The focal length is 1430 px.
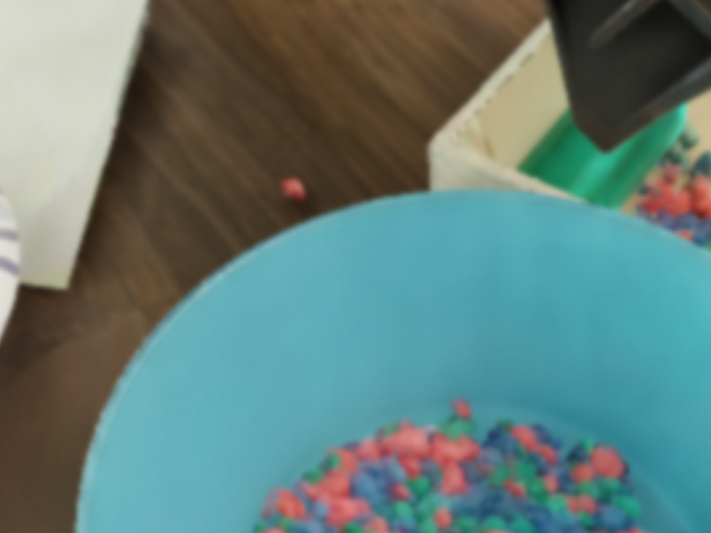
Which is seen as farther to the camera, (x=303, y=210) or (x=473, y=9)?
(x=473, y=9)

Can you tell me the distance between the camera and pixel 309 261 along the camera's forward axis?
1.223 ft

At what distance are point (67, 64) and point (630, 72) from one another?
223 mm

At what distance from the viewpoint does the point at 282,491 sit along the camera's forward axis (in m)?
0.380

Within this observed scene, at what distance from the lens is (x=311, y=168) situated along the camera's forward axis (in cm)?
47.4

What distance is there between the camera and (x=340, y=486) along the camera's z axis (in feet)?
1.266

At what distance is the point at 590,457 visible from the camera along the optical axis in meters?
0.392

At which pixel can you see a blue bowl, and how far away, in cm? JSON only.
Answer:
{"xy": [688, 414], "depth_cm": 36.8}

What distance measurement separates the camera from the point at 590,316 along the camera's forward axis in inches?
14.87

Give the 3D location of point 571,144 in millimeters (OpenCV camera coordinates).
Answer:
(64, -36, 429)

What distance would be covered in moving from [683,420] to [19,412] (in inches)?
7.41

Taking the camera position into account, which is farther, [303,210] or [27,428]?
[303,210]

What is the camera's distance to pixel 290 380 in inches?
15.02

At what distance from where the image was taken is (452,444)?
0.392 metres

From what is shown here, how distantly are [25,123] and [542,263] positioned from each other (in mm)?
201

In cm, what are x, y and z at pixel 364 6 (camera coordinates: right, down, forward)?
(0.3, -9.5, 52.4)

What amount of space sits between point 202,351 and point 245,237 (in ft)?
0.331

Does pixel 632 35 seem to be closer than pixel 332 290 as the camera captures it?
Yes
